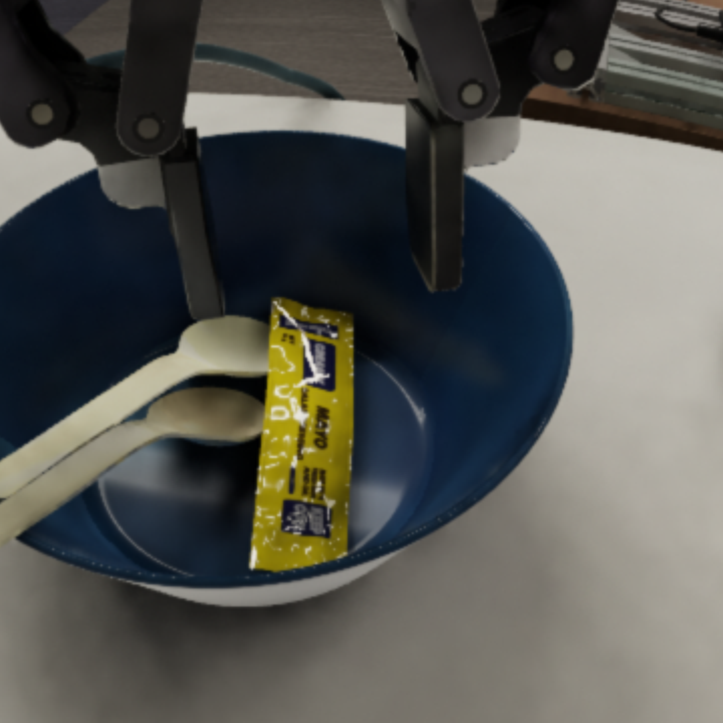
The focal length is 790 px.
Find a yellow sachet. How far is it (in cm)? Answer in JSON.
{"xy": [308, 354], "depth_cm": 25.9}
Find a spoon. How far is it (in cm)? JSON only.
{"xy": [227, 426], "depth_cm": 25.4}
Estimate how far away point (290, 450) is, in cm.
23.2
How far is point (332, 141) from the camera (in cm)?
25.7
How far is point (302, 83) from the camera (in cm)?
40.2
